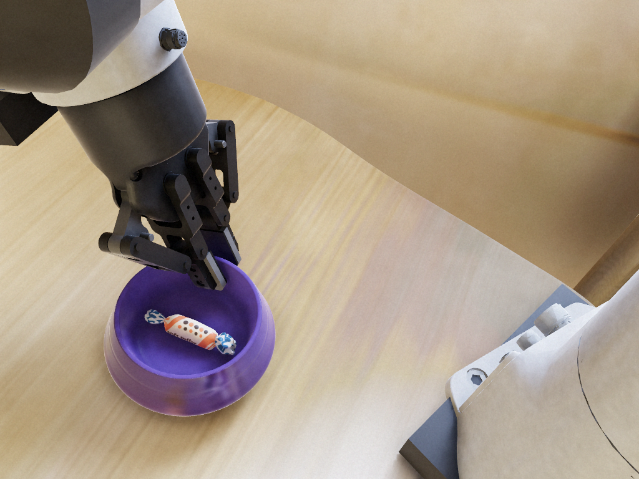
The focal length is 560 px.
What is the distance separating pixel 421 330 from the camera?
464 mm

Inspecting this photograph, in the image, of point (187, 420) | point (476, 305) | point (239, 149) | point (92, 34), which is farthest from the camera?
point (239, 149)

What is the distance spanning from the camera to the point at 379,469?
15.34 inches

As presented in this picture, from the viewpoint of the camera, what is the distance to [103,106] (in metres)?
0.28

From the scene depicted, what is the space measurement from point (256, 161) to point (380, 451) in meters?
0.30

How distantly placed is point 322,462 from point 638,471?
0.21 meters

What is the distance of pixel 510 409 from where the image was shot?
32.6cm

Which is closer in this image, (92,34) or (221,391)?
(92,34)

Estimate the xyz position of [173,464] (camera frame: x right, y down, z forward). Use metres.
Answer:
(-0.097, 0.150, 0.374)

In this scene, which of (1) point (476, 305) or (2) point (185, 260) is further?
(1) point (476, 305)

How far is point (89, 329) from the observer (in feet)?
1.40

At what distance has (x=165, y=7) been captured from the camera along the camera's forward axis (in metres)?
0.28

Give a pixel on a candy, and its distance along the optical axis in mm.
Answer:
(224, 341), 391 mm

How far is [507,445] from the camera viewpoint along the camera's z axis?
0.33 m

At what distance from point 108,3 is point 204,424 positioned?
0.31m

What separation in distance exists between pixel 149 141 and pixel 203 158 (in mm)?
58

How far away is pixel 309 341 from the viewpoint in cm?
44.4

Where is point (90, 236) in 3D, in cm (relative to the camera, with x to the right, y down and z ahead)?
(-19.6, -0.3, 47.9)
